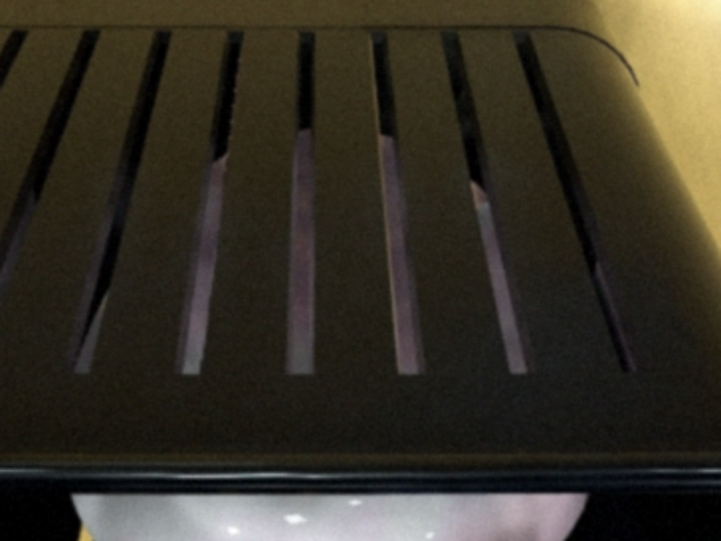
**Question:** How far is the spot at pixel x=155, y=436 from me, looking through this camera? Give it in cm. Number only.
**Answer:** 10.4

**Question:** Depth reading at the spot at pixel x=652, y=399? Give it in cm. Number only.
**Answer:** 10.9

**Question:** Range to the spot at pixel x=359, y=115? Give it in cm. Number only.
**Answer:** 15.2

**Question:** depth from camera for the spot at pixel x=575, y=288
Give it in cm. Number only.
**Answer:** 12.2

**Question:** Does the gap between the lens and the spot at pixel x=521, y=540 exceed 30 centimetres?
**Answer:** No.

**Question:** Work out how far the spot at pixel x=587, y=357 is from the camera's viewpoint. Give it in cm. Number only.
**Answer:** 11.3

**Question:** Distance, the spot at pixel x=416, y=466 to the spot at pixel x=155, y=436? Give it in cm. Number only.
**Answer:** 2.2

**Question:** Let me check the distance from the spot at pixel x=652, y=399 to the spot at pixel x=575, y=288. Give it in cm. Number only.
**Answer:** 1.7

